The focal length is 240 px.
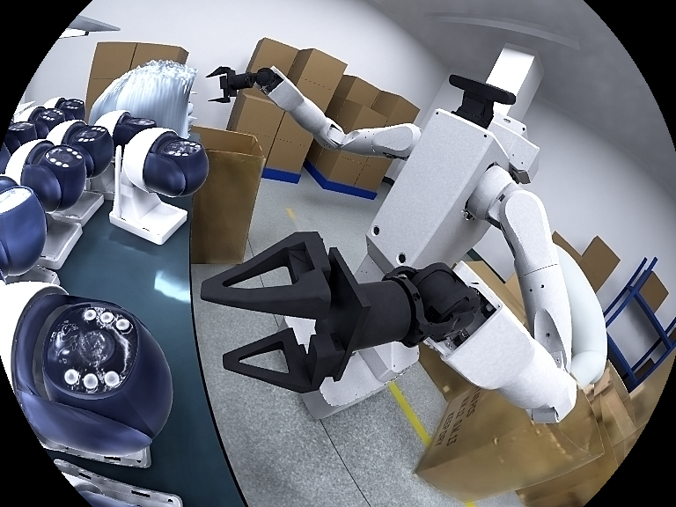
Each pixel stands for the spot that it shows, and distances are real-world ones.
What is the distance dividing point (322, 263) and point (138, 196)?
1.409 ft

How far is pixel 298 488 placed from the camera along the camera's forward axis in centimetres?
63.7

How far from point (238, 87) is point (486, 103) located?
2.433 feet

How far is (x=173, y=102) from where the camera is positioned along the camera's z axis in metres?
0.41

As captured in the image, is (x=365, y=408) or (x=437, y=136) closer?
(x=437, y=136)

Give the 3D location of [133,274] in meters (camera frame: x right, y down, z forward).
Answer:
(-0.322, 0.033, 0.287)

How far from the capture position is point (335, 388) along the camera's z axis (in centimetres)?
86.8

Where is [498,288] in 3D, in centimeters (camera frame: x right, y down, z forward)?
(112.9, 24.4, 144.2)

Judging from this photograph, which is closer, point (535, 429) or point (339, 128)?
point (535, 429)

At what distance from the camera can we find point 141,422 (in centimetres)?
7.6

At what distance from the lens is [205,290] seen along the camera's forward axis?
0.13 m

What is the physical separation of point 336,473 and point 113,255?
110.7 cm

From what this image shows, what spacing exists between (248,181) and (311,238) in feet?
3.81

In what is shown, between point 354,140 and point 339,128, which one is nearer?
point 354,140

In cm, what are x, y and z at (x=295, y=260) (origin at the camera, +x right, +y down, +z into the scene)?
(-2.8, 0.5, 15.7)

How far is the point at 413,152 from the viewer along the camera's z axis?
1.898 feet

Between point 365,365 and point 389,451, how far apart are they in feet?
1.62

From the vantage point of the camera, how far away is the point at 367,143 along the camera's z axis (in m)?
0.83

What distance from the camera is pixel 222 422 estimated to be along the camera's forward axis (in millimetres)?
747

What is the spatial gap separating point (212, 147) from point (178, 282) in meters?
1.37

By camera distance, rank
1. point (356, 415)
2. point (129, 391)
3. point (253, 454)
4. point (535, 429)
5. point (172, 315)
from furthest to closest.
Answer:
1. point (356, 415)
2. point (253, 454)
3. point (535, 429)
4. point (172, 315)
5. point (129, 391)

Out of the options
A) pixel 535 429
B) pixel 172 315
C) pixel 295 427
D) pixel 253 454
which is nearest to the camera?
pixel 172 315

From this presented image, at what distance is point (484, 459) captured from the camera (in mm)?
575
